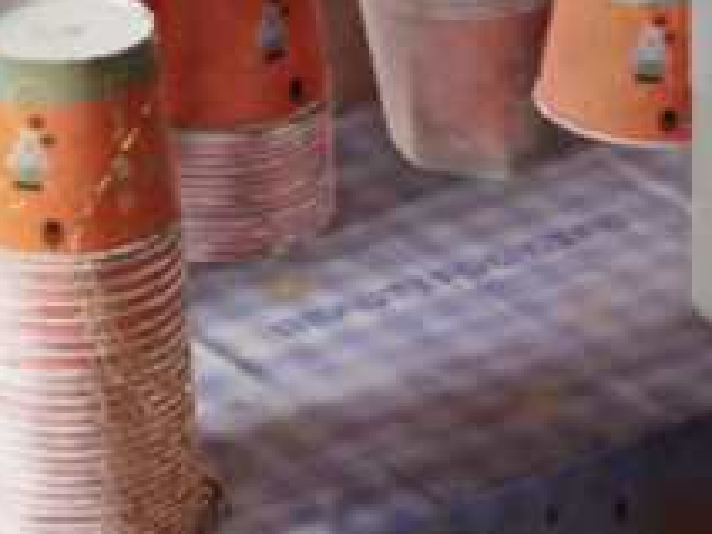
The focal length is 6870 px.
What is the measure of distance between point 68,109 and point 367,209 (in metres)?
0.659

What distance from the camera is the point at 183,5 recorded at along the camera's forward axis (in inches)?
195.17

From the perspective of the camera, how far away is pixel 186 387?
4.614 meters

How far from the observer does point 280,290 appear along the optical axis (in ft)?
16.371

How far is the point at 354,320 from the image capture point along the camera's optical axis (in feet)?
16.216

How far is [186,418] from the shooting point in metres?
4.618

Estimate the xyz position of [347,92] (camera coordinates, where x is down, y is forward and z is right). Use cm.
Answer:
(-13.4, 527.3, -0.6)

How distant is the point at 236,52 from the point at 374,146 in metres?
0.263

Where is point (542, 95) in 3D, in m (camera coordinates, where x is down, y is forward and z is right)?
(-0.125, 5.007, 0.136)

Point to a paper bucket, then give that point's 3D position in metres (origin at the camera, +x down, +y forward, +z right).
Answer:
(18, 139), at (-0.083, 4.489, -0.221)

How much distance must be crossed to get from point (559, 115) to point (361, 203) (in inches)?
8.09

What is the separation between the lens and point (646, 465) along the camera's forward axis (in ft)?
15.687

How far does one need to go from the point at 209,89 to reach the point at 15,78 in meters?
0.514

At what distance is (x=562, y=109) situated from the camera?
16.337 ft

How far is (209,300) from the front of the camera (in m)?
4.977
